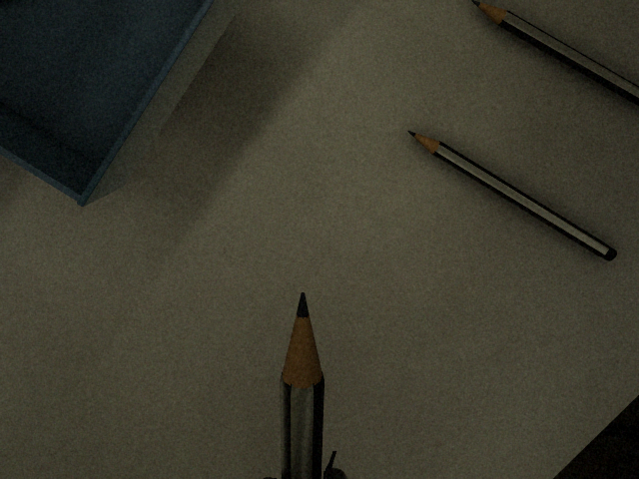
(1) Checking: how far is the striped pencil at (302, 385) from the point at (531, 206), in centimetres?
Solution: Around 19.6 cm.
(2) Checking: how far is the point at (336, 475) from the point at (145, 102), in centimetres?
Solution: Around 10.4 cm.
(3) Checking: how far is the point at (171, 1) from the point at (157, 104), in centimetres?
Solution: Around 4.2 cm.
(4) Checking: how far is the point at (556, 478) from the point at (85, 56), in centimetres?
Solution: Around 187.8 cm.
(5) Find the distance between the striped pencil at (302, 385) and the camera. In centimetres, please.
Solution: I'd estimate 7.5 cm.
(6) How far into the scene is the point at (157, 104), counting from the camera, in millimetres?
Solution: It's 131 mm away.
